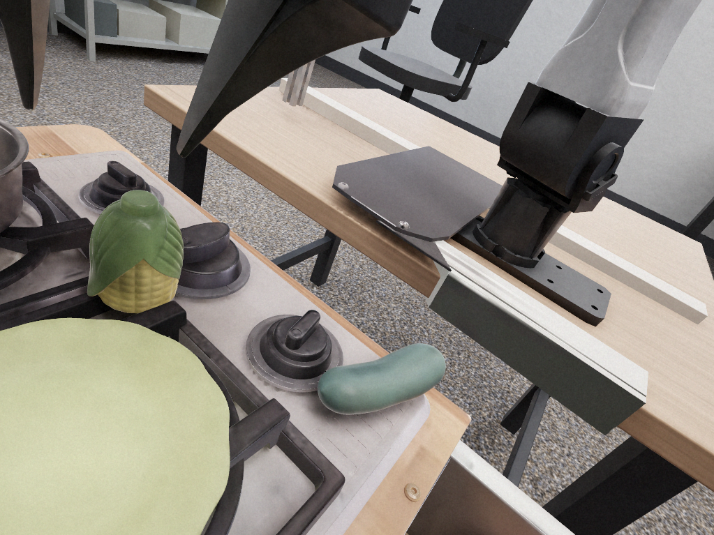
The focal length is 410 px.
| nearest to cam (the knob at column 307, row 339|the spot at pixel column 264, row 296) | the knob at column 307, row 339 |
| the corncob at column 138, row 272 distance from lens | 16.0 cm |
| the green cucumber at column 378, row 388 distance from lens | 17.5 cm |
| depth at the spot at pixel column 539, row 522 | 20.4 cm |
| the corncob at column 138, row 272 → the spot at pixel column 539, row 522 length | 21.8 cm |
